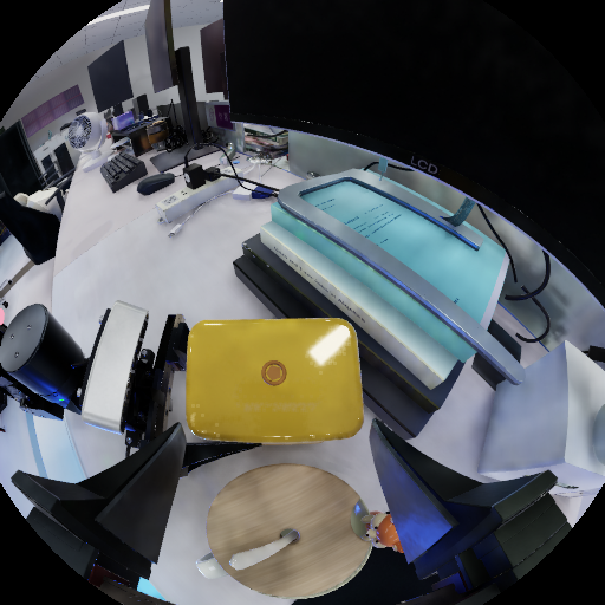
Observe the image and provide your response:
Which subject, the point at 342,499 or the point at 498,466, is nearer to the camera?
the point at 342,499

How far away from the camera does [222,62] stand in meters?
0.47

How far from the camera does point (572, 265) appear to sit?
0.308 ft

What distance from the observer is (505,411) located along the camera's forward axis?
0.18 metres

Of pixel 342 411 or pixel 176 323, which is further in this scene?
pixel 176 323

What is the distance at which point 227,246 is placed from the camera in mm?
353

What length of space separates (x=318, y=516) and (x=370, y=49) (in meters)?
0.32

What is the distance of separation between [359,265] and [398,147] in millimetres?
108

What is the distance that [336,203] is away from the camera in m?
0.26

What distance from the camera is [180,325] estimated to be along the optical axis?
182 millimetres

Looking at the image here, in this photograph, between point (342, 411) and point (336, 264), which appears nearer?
point (342, 411)

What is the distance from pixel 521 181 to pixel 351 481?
275 mm

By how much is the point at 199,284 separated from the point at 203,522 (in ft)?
0.94

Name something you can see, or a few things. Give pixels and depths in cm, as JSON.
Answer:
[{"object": "wooden mug lid", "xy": [240, 518], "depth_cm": 10.1}, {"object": "white power strip", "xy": [164, 207], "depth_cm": 37.3}, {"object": "black book", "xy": [284, 271], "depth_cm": 26.0}]

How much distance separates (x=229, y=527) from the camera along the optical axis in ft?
0.32

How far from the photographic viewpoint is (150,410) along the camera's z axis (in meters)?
0.15

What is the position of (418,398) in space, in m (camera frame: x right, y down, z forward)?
(0.103, 0.085, 0.187)

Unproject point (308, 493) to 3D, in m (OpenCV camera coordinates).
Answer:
(0.004, 0.114, 0.113)
